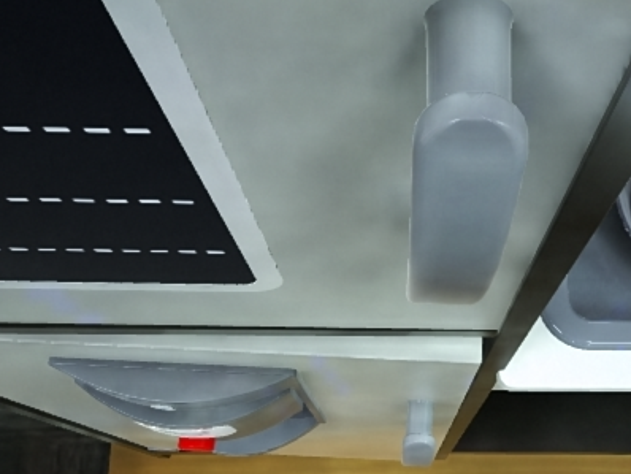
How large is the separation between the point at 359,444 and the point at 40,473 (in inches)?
26.27

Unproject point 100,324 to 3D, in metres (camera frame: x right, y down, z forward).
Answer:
(-0.084, 0.035, 0.353)

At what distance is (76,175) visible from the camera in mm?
205

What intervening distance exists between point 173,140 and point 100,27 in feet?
0.14

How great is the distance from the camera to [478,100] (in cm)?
12.2

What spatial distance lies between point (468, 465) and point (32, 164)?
2.552 feet

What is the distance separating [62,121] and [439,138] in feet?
0.28

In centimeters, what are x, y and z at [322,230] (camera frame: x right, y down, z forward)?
(0.2, -0.2, 23.4)

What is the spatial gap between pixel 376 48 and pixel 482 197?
0.03m

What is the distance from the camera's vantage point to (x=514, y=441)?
2.716ft

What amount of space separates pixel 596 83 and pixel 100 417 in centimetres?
52.6

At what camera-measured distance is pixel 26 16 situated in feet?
0.47

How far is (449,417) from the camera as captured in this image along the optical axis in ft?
1.66

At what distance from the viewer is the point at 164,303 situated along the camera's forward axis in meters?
0.32

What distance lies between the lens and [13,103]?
173mm

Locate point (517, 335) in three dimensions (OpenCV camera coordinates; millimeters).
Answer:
(79, 39, 335)

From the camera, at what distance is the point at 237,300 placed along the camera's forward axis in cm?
30.7

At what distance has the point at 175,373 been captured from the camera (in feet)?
1.27
